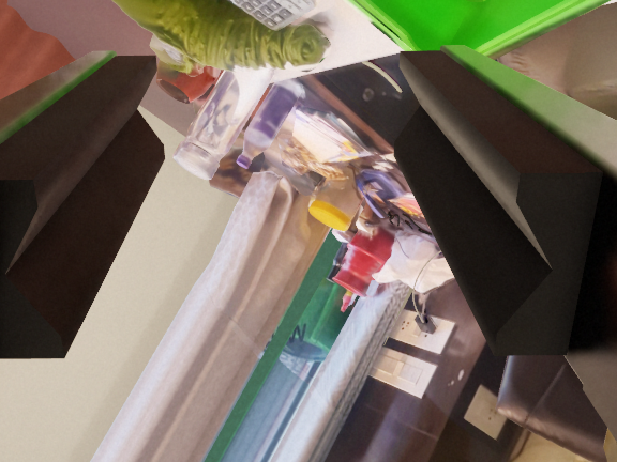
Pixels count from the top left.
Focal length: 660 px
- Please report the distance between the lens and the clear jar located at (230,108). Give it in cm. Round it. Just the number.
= 119
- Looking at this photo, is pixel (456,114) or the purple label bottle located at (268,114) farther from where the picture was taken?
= purple label bottle located at (268,114)
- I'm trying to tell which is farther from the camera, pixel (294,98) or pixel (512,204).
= pixel (294,98)
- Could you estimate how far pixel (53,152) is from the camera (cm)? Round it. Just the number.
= 7
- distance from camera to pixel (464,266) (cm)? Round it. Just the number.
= 8
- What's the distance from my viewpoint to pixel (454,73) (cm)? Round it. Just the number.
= 10
